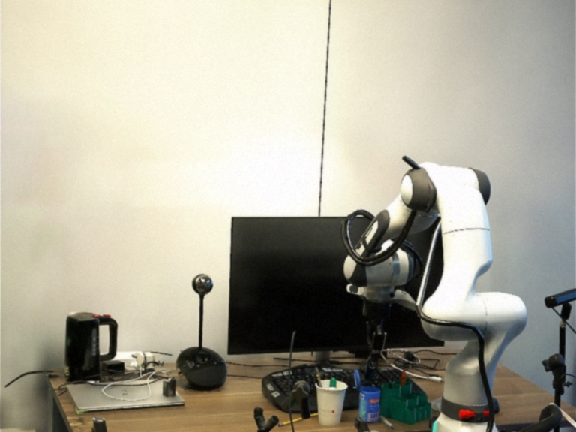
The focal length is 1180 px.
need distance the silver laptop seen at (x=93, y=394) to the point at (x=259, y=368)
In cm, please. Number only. 60
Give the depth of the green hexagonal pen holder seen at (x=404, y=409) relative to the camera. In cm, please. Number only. 330
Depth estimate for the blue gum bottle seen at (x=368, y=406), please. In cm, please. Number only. 328
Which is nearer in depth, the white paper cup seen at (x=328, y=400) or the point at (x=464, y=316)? point at (x=464, y=316)
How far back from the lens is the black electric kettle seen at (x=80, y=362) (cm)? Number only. 351
